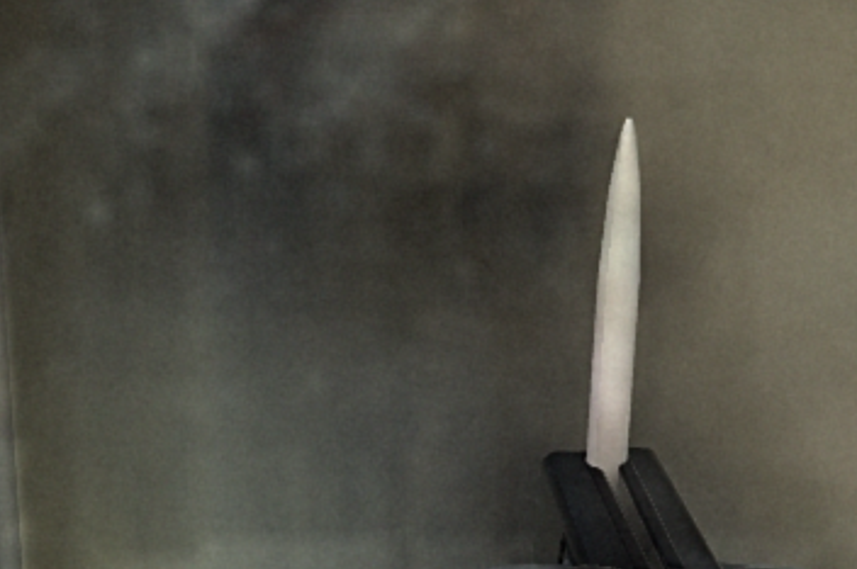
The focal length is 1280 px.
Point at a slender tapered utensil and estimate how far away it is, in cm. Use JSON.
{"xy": [612, 375], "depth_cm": 15.3}
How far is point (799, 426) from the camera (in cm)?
21.9
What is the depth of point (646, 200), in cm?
20.6
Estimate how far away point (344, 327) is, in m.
0.215
